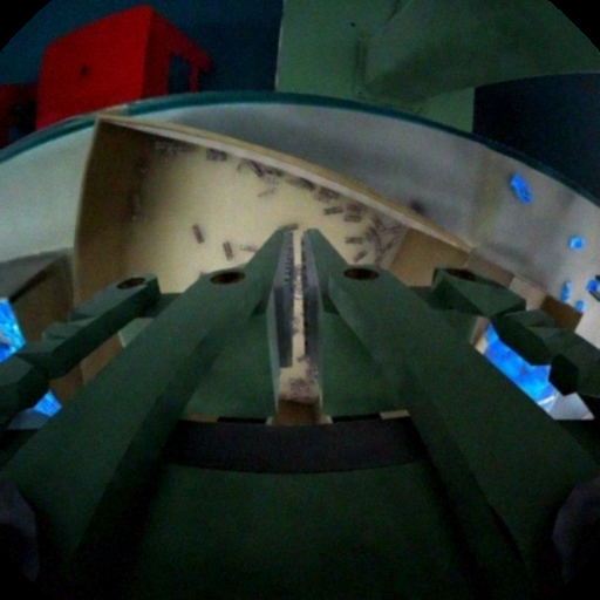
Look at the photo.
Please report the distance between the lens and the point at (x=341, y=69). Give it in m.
approx. 0.45m
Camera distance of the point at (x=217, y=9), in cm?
approx. 51cm
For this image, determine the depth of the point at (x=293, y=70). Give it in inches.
approx. 18in
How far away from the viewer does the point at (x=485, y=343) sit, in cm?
approx. 20cm
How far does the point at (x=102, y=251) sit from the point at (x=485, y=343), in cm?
approx. 32cm
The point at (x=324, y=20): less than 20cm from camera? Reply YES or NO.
NO
